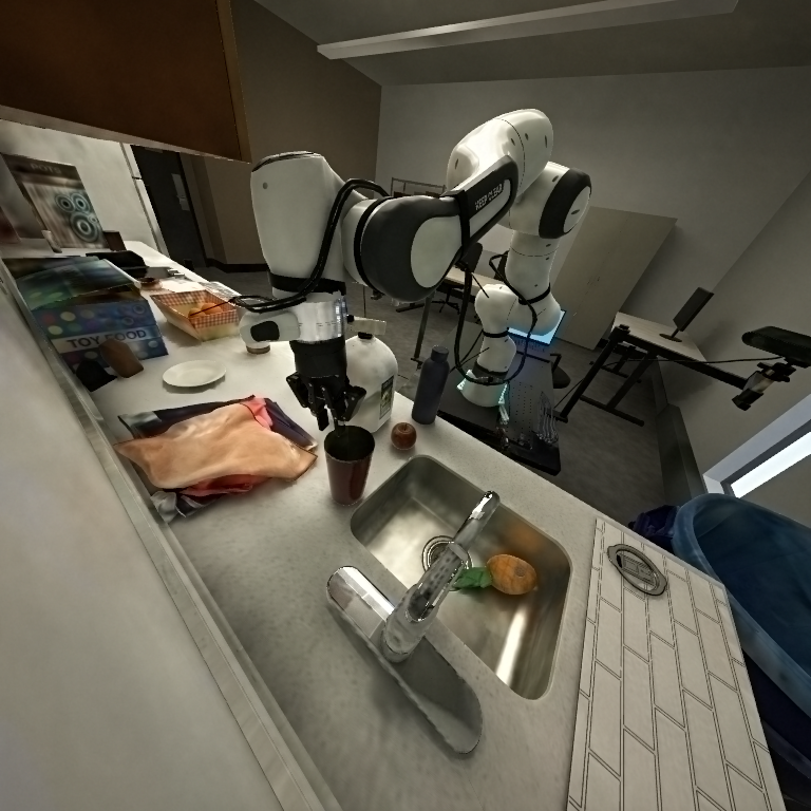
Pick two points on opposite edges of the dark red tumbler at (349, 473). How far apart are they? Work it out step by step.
Actual span ≈ 15.4 cm
Edge pixels: (349, 425), (349, 504)
Span in pixels = 504 - 425 = 79 px
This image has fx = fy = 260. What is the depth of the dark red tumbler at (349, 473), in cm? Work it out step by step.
Depth = focal length * actual span / span in pixels = 260 * 15.4 / 79 = 50.7 cm
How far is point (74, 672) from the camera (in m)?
0.09
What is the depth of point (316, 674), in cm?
32.7
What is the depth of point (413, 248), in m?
0.25
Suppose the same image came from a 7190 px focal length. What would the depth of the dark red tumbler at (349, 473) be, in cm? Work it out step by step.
Depth = focal length * actual span / span in pixels = 7190 * 15.4 / 79 = 1401.6 cm
